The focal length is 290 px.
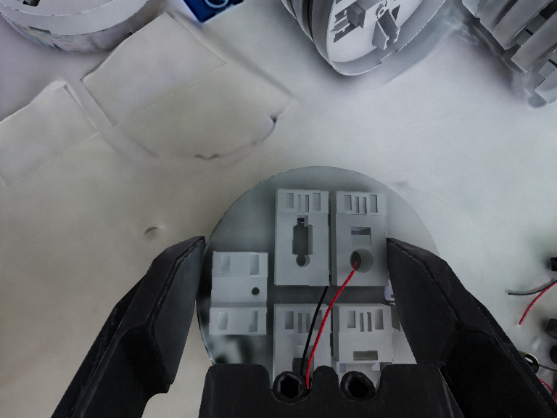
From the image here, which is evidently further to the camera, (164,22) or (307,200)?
(164,22)

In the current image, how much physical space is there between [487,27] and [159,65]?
0.715ft

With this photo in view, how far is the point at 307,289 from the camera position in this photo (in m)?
0.119

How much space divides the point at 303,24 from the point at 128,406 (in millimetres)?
181

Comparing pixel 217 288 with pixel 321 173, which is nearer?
pixel 217 288

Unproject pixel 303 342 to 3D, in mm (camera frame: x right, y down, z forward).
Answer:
(9, 49, 108)

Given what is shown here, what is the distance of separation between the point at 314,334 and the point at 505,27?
0.699ft

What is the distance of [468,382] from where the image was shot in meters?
0.076

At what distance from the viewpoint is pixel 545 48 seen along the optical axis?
0.166 metres

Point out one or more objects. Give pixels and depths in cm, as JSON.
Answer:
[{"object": "round housing", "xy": [84, 41], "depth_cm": 17.5}]

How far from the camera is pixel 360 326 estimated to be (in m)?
0.112

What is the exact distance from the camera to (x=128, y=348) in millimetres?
70

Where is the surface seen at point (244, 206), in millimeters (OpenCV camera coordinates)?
(-14, -1, 122)

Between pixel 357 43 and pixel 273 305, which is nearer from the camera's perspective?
pixel 273 305

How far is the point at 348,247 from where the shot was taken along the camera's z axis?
0.382 feet

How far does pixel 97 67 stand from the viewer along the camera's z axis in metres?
0.177

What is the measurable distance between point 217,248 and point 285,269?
0.094ft

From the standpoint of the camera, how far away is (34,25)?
6.46 inches
